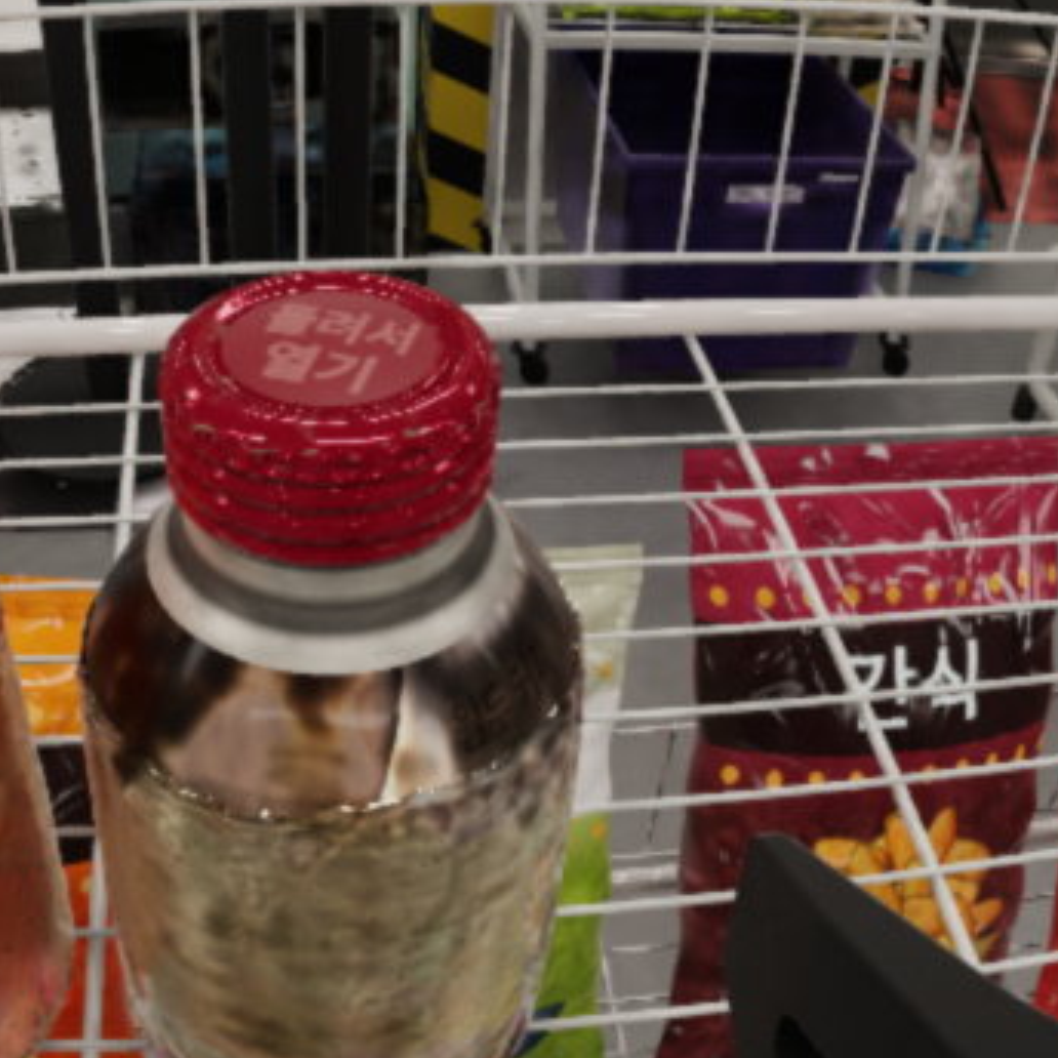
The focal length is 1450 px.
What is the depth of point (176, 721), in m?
0.161
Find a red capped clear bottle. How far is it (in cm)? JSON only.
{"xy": [416, 718], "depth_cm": 15.8}
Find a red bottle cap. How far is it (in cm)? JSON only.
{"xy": [373, 425], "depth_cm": 14.5}
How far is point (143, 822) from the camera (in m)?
0.170
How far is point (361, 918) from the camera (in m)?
0.165
